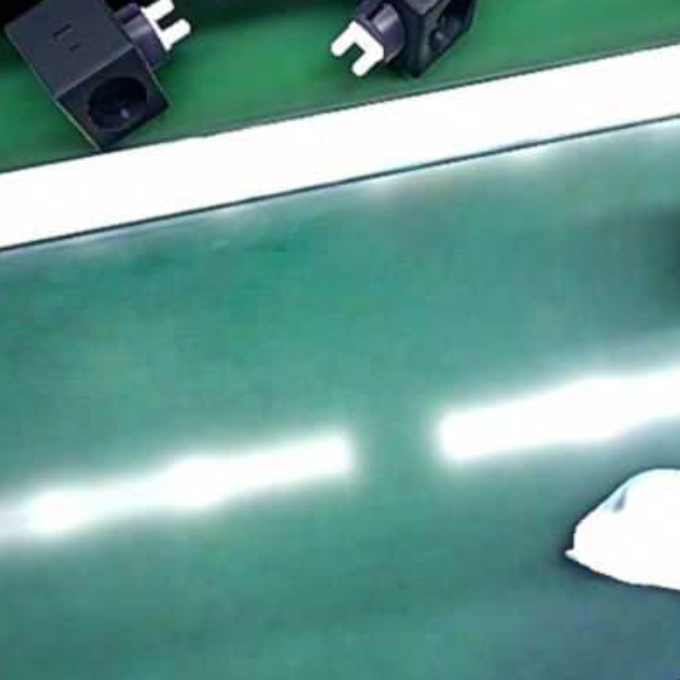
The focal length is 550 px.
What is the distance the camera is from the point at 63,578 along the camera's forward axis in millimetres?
340

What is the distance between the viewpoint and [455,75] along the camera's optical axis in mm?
396

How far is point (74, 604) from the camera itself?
0.336m

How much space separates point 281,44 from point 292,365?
0.223 meters

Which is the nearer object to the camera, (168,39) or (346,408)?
(346,408)

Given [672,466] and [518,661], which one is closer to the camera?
[518,661]

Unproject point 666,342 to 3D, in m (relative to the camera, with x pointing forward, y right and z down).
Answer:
(0.348, 0.213, 0.004)

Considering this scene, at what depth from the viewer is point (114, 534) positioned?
13.54 inches

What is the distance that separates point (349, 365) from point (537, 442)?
13.1 centimetres

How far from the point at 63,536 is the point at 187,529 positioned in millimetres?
79

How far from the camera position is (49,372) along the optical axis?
0.370 metres

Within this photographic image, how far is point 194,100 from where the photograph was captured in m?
0.404

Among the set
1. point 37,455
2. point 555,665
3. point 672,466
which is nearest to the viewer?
point 555,665

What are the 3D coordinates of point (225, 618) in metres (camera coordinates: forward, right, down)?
(0.328, -0.071, 0.175)

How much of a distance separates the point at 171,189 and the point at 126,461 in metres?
0.181

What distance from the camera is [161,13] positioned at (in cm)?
38.3

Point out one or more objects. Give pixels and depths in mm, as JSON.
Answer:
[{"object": "black socket cube", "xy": [63, 35], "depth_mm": 351}, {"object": "white scrap", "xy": [637, 541], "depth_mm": 280}]

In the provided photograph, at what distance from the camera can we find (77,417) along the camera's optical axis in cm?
36.2
